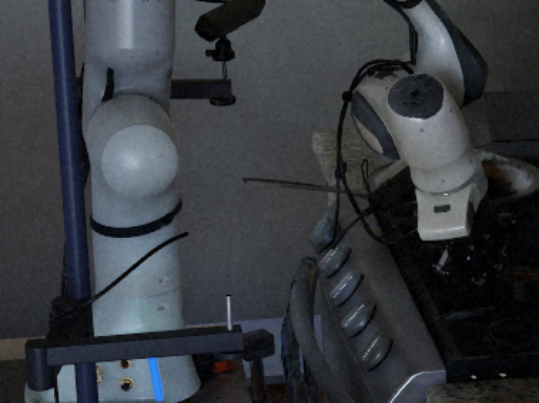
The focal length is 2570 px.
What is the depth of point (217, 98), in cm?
362.9
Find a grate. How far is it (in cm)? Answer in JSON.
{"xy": [435, 284], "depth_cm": 354.9}
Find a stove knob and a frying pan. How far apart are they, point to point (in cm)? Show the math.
Stove knob: pixel (362, 311), depth ~ 348.6 cm
Frying pan: pixel (261, 181), depth ~ 366.5 cm
Difference in the image plane ~ 22.6 cm
Depth difference = 366.5 - 348.6 = 17.9 cm
Distance = sqrt(difference in the image plane**2 + depth difference**2) = sqrt(22.6**2 + 17.9**2) = 28.8 cm
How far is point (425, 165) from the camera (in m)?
3.153
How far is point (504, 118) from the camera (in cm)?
416.7
